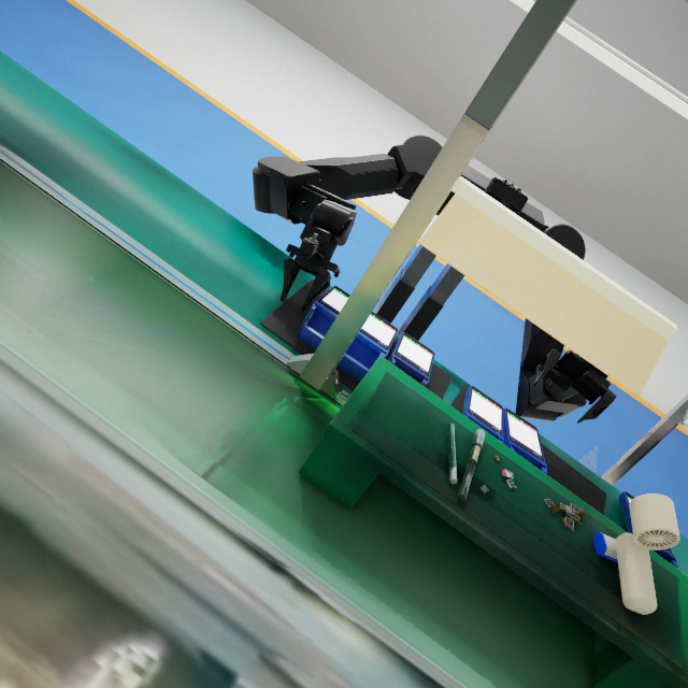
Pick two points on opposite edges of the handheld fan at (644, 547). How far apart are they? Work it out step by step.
Real size: about 16.5 cm
Opposite edges: (625, 606), (663, 495)
Apparent size = sqrt((663 - 625)^2 + (606 - 495)^2) = 117 px
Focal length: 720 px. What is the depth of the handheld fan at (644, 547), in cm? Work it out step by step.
Depth = focal length * real size / apparent size = 720 * 16.5 / 117 = 101.5 cm
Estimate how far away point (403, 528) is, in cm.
106.9
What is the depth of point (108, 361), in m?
1.022
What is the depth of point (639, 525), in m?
1.028
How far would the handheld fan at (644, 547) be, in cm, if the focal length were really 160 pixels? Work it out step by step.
Depth = focal length * real size / apparent size = 160 * 16.5 / 117 = 22.6 cm
